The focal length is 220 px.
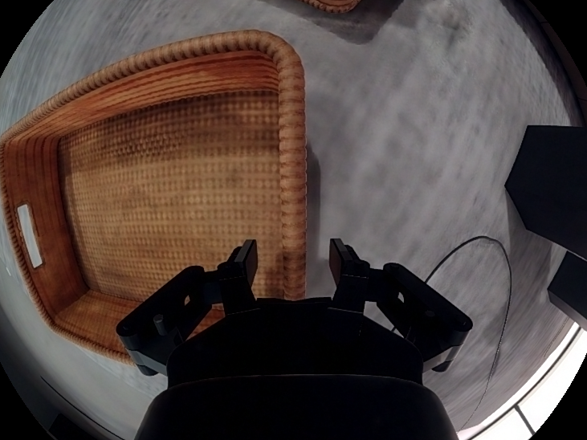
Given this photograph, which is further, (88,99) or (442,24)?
(442,24)

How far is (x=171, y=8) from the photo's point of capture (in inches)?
6.61

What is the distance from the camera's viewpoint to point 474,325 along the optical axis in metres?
0.328

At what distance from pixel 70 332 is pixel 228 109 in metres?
0.379

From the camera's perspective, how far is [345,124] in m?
0.224

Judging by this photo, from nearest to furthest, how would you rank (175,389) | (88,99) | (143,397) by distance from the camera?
1. (175,389)
2. (88,99)
3. (143,397)

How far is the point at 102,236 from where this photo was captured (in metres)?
0.246

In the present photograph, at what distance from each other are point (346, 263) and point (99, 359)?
0.701 m

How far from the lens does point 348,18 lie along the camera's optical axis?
0.184m

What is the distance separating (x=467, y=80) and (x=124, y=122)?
1.513ft

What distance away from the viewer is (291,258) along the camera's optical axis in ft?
0.426

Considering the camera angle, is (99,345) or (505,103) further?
(505,103)

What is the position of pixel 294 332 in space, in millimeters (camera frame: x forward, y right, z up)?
(68, 0, -38)

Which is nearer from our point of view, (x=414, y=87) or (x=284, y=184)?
(x=284, y=184)

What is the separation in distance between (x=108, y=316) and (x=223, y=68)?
1.159 feet

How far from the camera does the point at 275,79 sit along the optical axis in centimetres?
16.5

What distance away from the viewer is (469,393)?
1.489 ft

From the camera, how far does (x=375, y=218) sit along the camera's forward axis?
0.838 ft

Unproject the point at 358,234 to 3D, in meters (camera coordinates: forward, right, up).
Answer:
(0.260, 0.078, -0.017)

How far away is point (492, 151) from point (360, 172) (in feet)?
0.753

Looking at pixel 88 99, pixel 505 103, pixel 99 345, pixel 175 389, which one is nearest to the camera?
pixel 175 389

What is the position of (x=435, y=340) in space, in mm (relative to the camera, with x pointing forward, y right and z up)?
(63, 53, -45)

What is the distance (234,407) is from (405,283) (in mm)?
92
